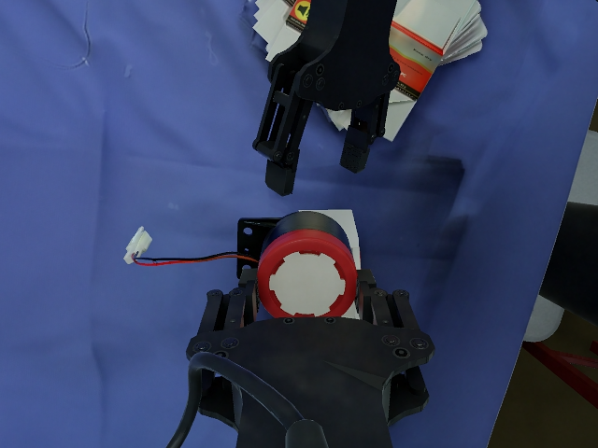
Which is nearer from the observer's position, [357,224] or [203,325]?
[203,325]

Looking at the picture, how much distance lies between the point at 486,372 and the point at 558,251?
0.15m

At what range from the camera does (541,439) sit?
124.1 centimetres

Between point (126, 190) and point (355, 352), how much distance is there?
322 millimetres

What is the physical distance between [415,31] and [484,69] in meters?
0.08

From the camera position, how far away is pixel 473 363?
42.0 centimetres

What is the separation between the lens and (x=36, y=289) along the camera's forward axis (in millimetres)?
409

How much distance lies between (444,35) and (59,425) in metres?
0.54

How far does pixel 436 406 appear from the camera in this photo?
1.397 ft

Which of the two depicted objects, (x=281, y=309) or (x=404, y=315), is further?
(x=281, y=309)

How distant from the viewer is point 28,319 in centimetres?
41.4

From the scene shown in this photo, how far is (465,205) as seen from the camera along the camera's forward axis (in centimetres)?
39.6

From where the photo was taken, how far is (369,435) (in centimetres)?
11.3

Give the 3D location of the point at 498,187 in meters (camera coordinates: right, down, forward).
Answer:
(0.191, -0.035, 0.393)

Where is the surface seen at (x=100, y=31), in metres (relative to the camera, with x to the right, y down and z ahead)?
(-0.182, -0.177, 0.376)

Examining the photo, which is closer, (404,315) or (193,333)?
(404,315)

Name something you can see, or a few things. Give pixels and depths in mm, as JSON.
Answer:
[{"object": "flat box", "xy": [264, 25], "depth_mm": 358}]

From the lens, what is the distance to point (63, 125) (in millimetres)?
389
